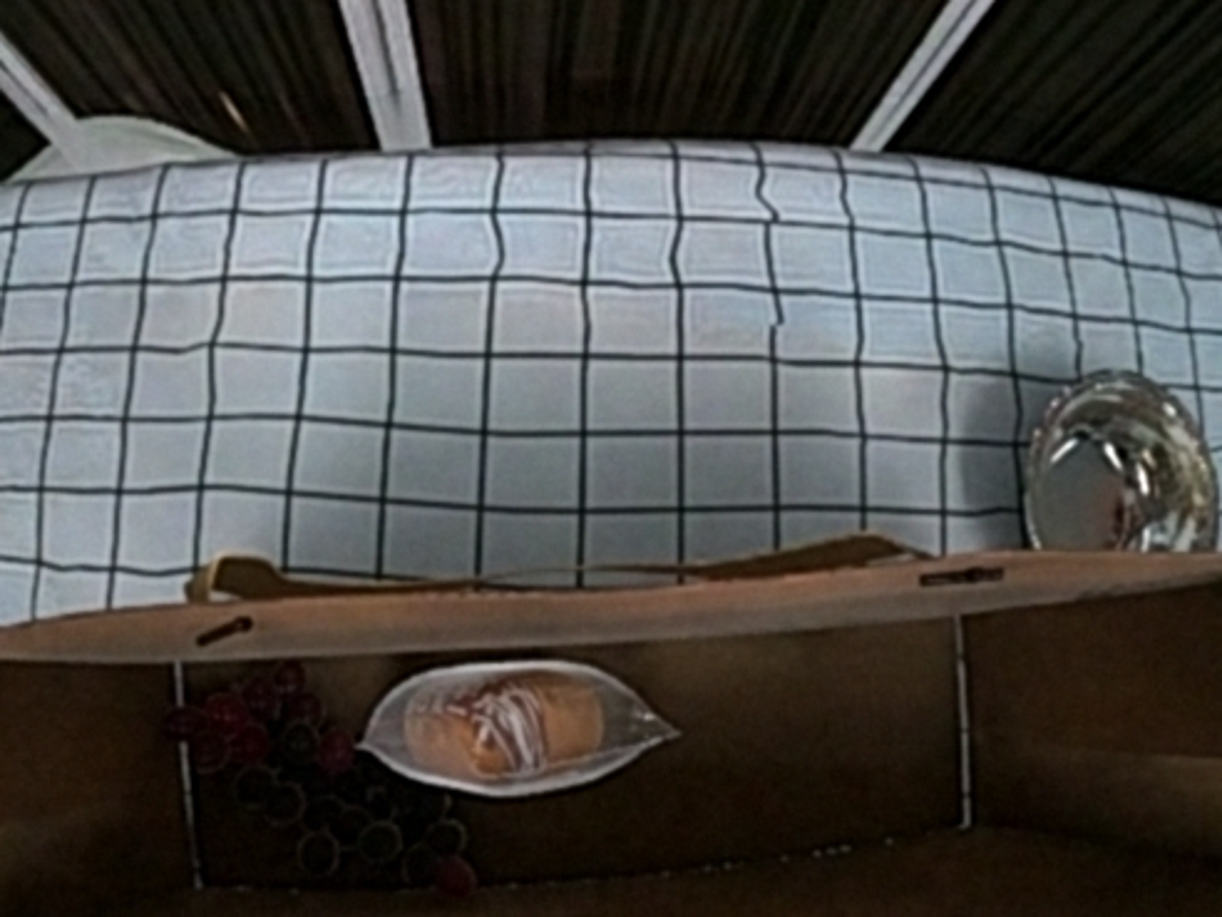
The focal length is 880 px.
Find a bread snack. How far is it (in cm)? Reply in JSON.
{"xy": [460, 744], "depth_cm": 31.4}
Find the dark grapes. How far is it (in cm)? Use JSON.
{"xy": [334, 801], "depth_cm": 37.3}
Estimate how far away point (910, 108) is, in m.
0.842
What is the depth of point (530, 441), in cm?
42.8
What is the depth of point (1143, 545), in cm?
41.6
